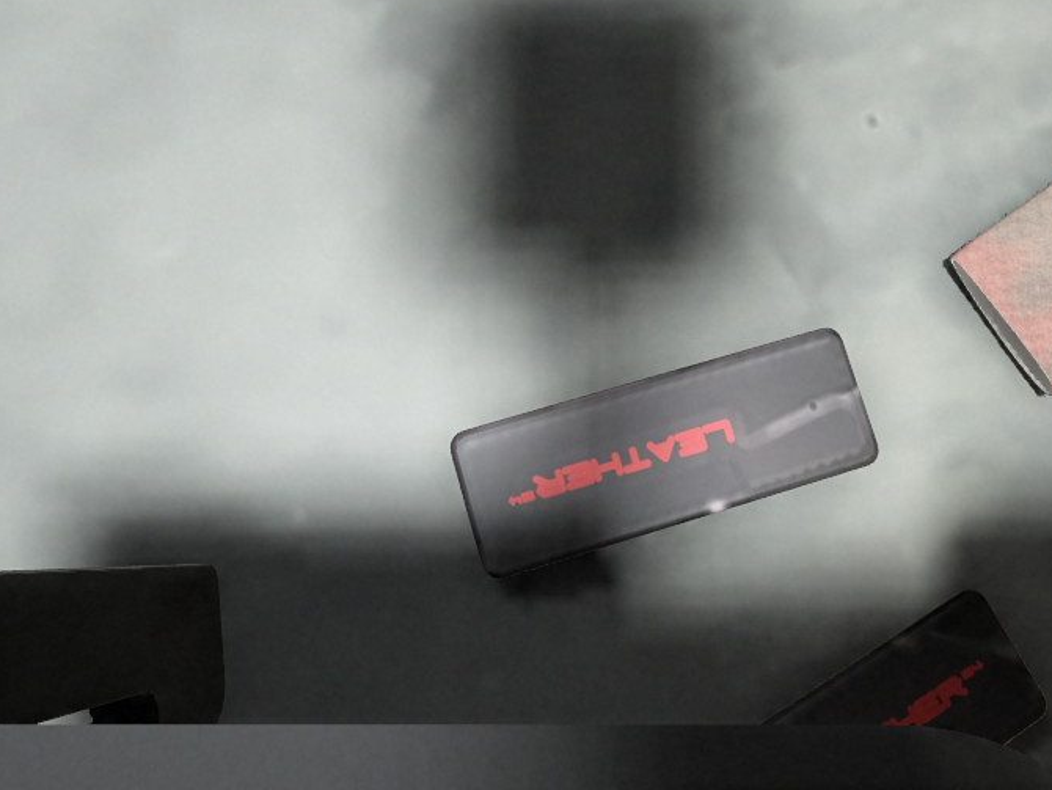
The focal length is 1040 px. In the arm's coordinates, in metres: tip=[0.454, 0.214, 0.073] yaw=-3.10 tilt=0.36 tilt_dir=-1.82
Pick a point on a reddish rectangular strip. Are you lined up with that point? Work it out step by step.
Reddish rectangular strip: pixel (1041, 307)
Spot straight below the gripper: (603, 586)
Offset right in the picture ≈ 0.072 m
Offset up in the picture ≈ 0.044 m
Picture right, in the arm's axes = (cos(yaw), sin(yaw)) = (cos(-3.10), sin(-3.10)) = (-0.999, -0.042)
Picture up, in the arm's axes = (-sin(yaw), cos(yaw)) = (0.042, -0.999)
Move = offset right × picture right + offset up × picture up = 0.072 × (-0.999, -0.042) + 0.044 × (0.042, -0.999) = (-0.070, -0.047) m
Goal = tip + move = (0.454, 0.214) + (-0.070, -0.047) = (0.384, 0.167) m
Distance to move = √((-0.070)² + (-0.047)²) = 0.084 m
Lined up (within 0.02 m)? 0.084 ≥ 0.02, so no
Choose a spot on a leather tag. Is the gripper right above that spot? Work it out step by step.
Leather tag: pixel (595, 456)
Spot straight below the gripper: (603, 586)
Offset right in the picture ≈ -0.001 m
Offset up in the picture ≈ 0.020 m
Picture right, in the arm's axes = (cos(yaw), sin(yaw)) = (cos(-3.10), sin(-3.10)) = (-0.999, -0.042)
Picture up, in the arm's axes = (-sin(yaw), cos(yaw)) = (0.042, -0.999)
Move = offset right × picture right + offset up × picture up = -0.001 × (-0.999, -0.042) + 0.020 × (0.042, -0.999) = (0.002, -0.020) m
Goal = tip + move = (0.454, 0.214) + (0.002, -0.020) = (0.456, 0.194) m
Distance to move = √(0.002² + (-0.020)²) = 0.02010 m
Lined up (within 0.02 m)? 0.02010 ≥ 0.02, so no
